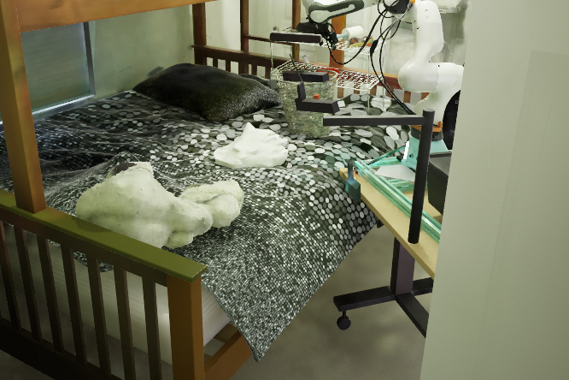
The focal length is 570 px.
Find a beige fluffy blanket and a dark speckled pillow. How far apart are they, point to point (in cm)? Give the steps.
Beige fluffy blanket: at (112, 199), depth ≈ 152.7 cm
Dark speckled pillow: at (181, 88), depth ≈ 289.8 cm
Gap across the image ≈ 43.9 cm
Depth gap = 289.8 - 152.7 = 137.1 cm
Distance = √(gap across the image² + depth gap²) = √(43.9² + 137.1²) = 144.0 cm
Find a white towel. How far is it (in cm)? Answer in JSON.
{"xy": [259, 151], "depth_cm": 224.6}
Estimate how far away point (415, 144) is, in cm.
216.3
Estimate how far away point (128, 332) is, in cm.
155.4
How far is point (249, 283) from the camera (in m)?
1.699
